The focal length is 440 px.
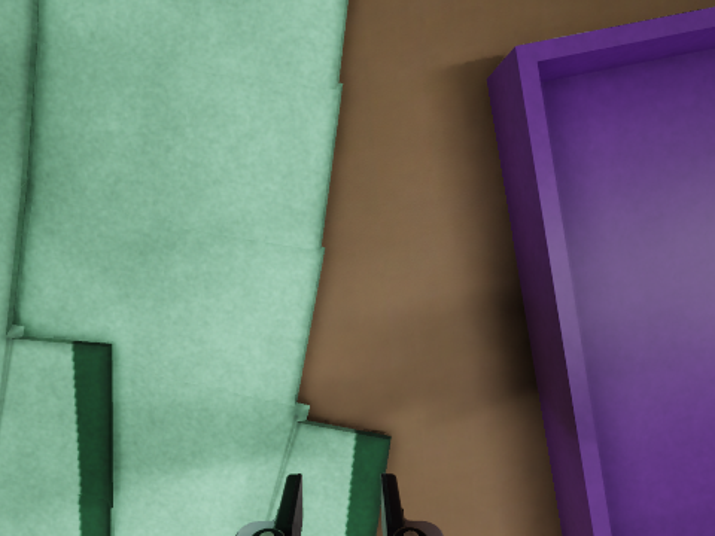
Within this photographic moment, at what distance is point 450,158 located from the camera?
0.227m

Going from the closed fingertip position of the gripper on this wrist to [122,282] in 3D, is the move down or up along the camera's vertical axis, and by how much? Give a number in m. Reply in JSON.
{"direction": "up", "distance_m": 0.088}

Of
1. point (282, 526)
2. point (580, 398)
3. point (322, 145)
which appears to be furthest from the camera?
point (322, 145)

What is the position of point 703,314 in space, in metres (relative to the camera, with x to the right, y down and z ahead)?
(0.178, 0.024, 0.231)

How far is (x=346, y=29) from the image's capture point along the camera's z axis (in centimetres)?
22.1

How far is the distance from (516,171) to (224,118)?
0.471ft

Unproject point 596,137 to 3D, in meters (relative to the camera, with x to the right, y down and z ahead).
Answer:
(0.119, -0.065, 0.223)

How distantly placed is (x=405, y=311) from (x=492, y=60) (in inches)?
5.29

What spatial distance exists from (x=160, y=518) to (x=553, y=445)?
0.685 ft

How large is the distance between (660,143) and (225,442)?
0.881 feet

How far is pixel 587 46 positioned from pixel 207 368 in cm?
22.8

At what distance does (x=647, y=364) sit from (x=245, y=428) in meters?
0.211

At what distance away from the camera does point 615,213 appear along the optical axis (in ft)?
0.742

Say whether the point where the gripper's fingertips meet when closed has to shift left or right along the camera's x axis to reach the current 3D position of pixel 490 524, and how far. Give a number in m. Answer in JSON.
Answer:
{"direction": "right", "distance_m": 0.079}

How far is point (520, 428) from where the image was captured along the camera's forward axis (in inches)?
9.38

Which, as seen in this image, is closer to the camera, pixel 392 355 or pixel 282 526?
pixel 282 526

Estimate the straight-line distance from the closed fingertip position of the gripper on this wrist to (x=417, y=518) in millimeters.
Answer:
79

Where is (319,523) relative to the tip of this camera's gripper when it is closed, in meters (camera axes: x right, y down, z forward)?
(-0.014, 0.040, 0.049)

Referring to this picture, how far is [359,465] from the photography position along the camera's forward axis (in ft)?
0.764

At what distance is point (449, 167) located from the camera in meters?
0.227

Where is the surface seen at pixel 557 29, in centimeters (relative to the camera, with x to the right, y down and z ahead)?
(10.0, -11.9, 22.3)

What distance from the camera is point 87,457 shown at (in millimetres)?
225

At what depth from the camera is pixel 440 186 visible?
228 millimetres

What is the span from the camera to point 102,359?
0.727 ft

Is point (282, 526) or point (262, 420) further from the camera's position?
point (262, 420)

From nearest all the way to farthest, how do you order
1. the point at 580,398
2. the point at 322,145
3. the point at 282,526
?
the point at 282,526 < the point at 580,398 < the point at 322,145

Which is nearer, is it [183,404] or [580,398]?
[580,398]
